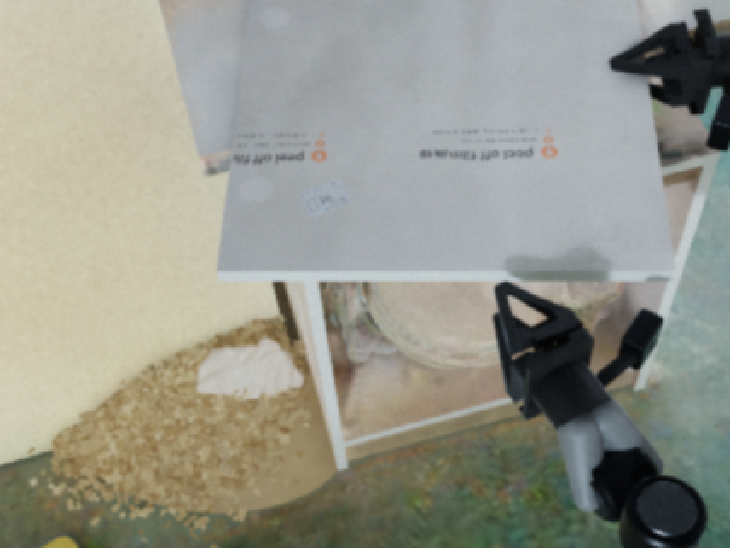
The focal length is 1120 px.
<question>Compute the depth of point (273, 303) in camera coordinates. Use feet. No need to be exact. Don't use digits.</question>
<answer>six feet</answer>
<question>Relative to the camera, is the light grey panel at (425, 149) nearer than point (207, 291)? Reply YES or NO.</question>
<answer>YES</answer>
<question>For point (111, 55) and point (396, 152), whose distance to the camera is larger?</question>
<answer>point (111, 55)</answer>
<question>Tell me if point (626, 463) is farther away than point (86, 345). Reply YES or NO.</question>
<answer>NO</answer>
<question>Camera-to-point (602, 53) range? Use feet. No need to be exact. Don't use digits.</question>
<answer>four feet</answer>
<question>How distant is the light grey panel at (425, 149) from point (111, 55)? Use feet. No need to be exact. Don't use digits.</question>
<answer>two feet</answer>
